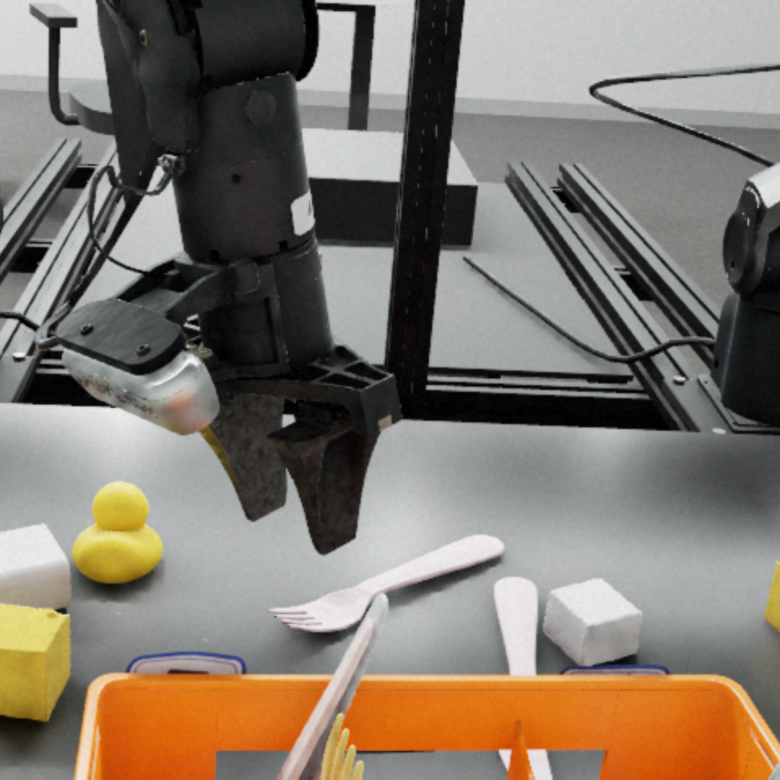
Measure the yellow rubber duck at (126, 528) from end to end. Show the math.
Real size ≈ 5.1 cm
Edge pixels: (102, 583), (142, 493)
Size in the image = √((142 − 102)² + (583 − 493)²) = 98 px
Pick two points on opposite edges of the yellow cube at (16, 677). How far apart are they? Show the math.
Real size ≈ 4.8 cm
Edge pixels: (11, 716), (26, 606)
Size in the image = √((26 − 11)² + (716 − 606)²) = 111 px
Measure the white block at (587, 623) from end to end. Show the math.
Real size ≈ 4.7 cm
Edge pixels: (546, 634), (638, 610)
Size in the image = √((638 − 546)² + (634 − 610)²) = 95 px
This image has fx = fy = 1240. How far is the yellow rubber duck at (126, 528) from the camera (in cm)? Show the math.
Depth = focal length × real size / size in the image = 1240 × 5.1 / 98 = 64.5 cm
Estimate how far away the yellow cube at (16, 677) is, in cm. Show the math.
Depth = focal length × real size / size in the image = 1240 × 4.8 / 111 = 53.6 cm
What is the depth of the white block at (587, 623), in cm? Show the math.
Depth = focal length × real size / size in the image = 1240 × 4.7 / 95 = 61.3 cm
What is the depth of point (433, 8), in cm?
81.3
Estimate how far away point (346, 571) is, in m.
0.668
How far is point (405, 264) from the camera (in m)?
0.882
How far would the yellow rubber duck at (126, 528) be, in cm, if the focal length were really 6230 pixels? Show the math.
Depth = focal length × real size / size in the image = 6230 × 5.1 / 98 = 324.2 cm
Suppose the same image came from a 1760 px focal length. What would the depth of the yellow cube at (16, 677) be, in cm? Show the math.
Depth = focal length × real size / size in the image = 1760 × 4.8 / 111 = 76.1 cm
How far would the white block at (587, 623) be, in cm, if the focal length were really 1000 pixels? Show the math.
Depth = focal length × real size / size in the image = 1000 × 4.7 / 95 = 49.5 cm
